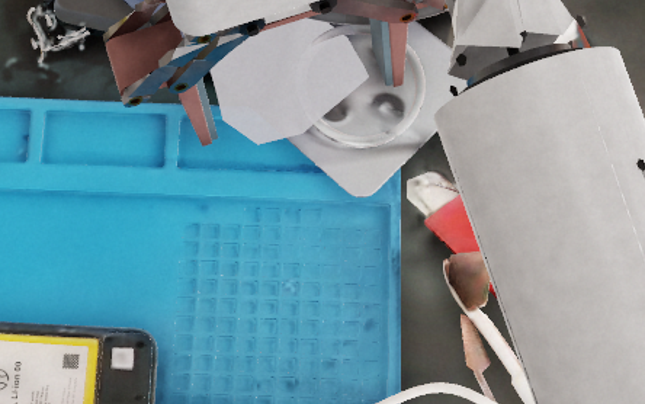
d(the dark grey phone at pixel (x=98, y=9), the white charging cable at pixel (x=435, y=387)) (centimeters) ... 22.8
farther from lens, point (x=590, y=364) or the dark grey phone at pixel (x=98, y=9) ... dark grey phone at pixel (x=98, y=9)
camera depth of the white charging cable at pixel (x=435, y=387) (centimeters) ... 82.5
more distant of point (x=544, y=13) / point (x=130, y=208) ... point (x=130, y=208)
